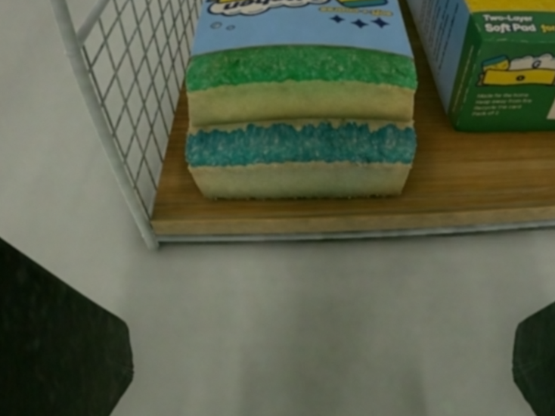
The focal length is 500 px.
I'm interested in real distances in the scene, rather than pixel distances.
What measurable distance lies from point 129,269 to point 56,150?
7.8 cm

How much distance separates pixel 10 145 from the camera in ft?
0.71

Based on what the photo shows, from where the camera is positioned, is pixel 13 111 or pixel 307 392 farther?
pixel 13 111

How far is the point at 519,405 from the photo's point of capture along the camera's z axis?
0.440ft

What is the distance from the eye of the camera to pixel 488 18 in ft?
0.50

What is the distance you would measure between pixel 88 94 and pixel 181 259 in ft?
0.24

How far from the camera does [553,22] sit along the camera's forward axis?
0.489 ft

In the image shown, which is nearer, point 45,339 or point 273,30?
point 45,339

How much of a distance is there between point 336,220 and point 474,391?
0.07 m

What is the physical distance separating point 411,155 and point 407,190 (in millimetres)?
19

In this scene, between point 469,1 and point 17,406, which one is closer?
point 17,406

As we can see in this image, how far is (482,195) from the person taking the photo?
0.16m

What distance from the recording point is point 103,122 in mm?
129

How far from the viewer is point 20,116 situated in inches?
9.03

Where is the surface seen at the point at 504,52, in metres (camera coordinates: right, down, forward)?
(0.075, -0.050, 0.148)

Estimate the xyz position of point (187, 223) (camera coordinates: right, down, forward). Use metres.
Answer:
(-0.030, 0.005, 0.165)

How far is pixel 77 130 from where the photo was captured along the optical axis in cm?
22.0

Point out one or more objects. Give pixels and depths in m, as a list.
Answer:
- wire shelf [481, 175]: 0.168 m
